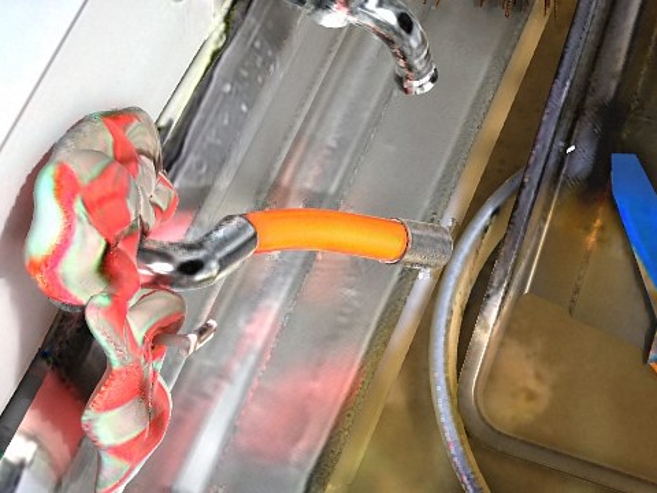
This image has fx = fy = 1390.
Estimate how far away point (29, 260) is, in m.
0.530
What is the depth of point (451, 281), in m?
0.880
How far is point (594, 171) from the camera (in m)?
0.912
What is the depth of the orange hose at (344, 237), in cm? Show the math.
Actual span ≈ 2.0 cm
Endpoints: (343, 253), (346, 212)
Span in the image = √((346 - 343)² + (253 - 212)²) = 41 px
Depth = focal length × actual span / span in the image = 1390 × 2.0 / 41 = 67.8 cm
